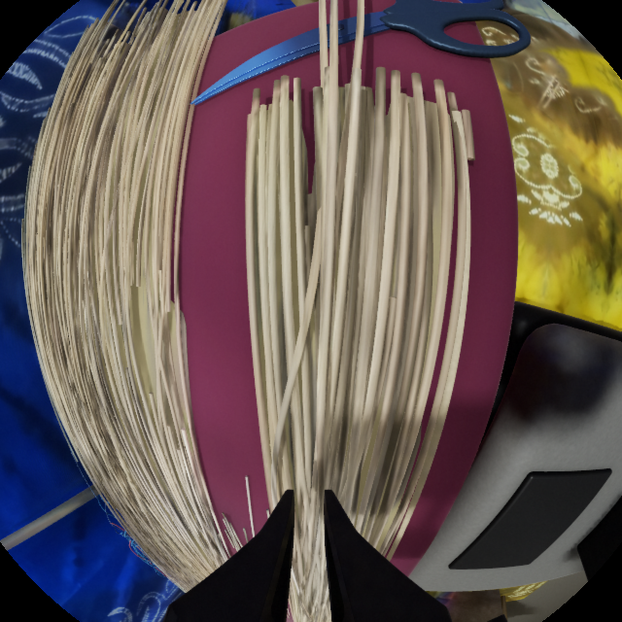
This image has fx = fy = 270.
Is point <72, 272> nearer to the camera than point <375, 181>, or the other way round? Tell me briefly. Out of point <375, 181> and point <72, 272>, closest to the camera is point <375, 181>.
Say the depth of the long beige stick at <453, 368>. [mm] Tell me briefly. The long beige stick at <453, 368> has a depth from the camera of 96 millimeters.
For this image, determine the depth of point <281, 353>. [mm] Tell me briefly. Point <281, 353> has a depth from the camera of 120 millimeters.
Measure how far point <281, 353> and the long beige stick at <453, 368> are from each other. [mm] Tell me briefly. Going straight from point <281, 353> to the long beige stick at <453, 368> covers 75 millimeters.
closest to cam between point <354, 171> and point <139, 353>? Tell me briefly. Weighing point <354, 171> against point <139, 353> for camera distance, the nearer is point <354, 171>.
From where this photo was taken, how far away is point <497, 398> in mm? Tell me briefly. From the lens, point <497, 398> is about 245 millimeters away.
